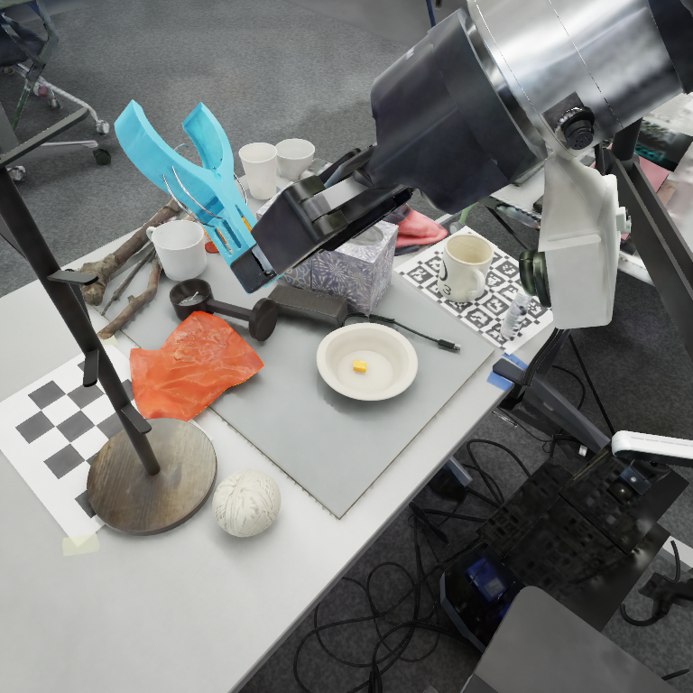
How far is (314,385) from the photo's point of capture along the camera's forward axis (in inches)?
33.56

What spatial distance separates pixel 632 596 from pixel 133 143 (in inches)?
61.83

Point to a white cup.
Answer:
(260, 179)

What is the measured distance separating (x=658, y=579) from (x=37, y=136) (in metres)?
1.602

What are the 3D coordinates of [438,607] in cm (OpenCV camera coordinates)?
(23.0, 65.1, 135.1)

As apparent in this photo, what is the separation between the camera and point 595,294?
0.664 feet

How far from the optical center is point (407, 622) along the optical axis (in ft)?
4.281

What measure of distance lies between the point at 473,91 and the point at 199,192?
173mm

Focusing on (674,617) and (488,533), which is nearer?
(488,533)

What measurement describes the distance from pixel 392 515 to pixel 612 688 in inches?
11.80

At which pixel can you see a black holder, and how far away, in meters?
(263, 310), 0.870 meters

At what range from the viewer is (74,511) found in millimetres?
711

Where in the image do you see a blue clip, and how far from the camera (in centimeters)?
(221,200), 31.8 centimeters

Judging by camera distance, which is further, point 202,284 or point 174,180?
point 202,284

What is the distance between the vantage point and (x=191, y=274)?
0.985 metres

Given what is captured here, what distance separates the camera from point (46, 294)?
96.5cm

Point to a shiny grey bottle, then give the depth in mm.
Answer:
[516, 312], 886 mm

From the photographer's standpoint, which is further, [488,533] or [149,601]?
[488,533]

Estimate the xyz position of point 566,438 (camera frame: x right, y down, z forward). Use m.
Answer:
(0.664, 0.279, 1.638)

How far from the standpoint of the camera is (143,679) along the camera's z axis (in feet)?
1.953

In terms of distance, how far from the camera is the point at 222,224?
32.4cm

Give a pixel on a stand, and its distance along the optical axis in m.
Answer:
(155, 485), 0.725 m

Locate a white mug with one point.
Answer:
(187, 237)
